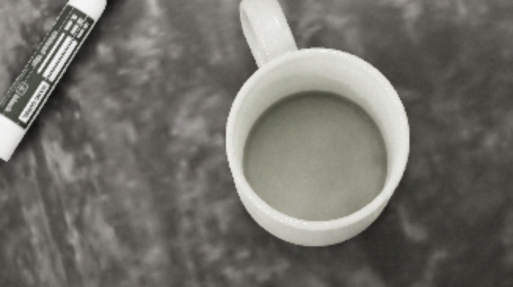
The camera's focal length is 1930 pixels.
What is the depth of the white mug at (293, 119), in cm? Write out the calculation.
Actual size ≈ 8.1 cm
Opposite edges: (230, 112), (409, 132)
Apparent size = √((409 − 230)² + (132 − 112)²) = 180 px
Distance from the camera = focal length × actual size / apparent size = 1930 × 8.1 / 180 = 86.8 cm
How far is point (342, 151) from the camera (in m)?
0.950
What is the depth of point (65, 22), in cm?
95.2
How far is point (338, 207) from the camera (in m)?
0.945
